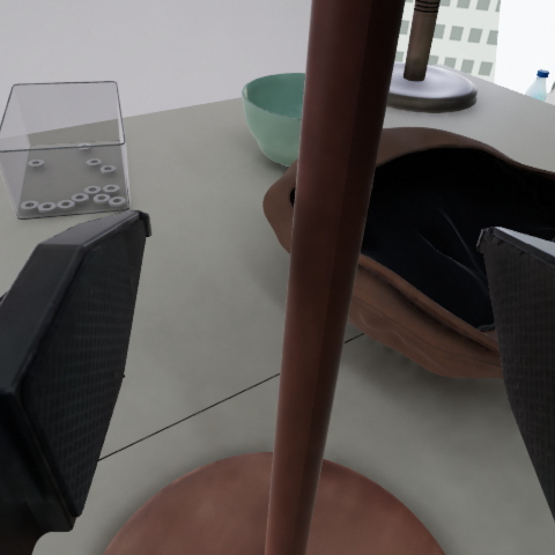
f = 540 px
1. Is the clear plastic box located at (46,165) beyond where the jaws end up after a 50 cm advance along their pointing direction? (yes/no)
No
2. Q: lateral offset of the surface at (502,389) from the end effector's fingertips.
11.6 cm to the right
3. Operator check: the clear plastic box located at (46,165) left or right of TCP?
Left
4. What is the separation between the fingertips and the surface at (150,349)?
Approx. 23.7 cm
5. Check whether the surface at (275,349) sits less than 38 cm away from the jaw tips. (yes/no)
Yes
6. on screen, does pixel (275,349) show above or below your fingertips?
Below
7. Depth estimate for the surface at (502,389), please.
Approx. 30.9 cm
